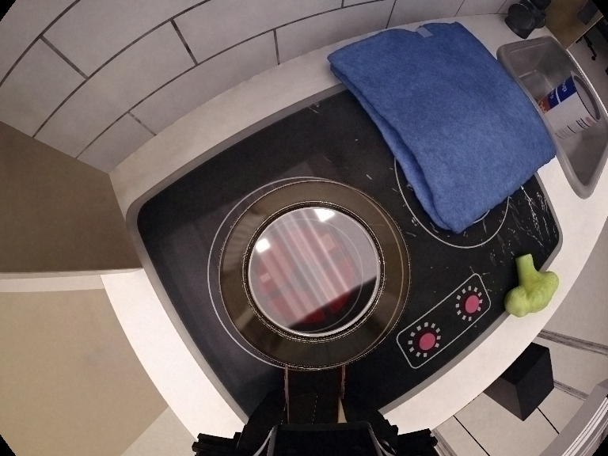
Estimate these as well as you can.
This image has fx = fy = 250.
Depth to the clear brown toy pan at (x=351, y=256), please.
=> Approx. 0.127 m.
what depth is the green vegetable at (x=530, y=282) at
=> Approx. 0.112 m.
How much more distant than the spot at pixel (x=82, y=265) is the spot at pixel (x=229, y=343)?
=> Approx. 0.043 m.
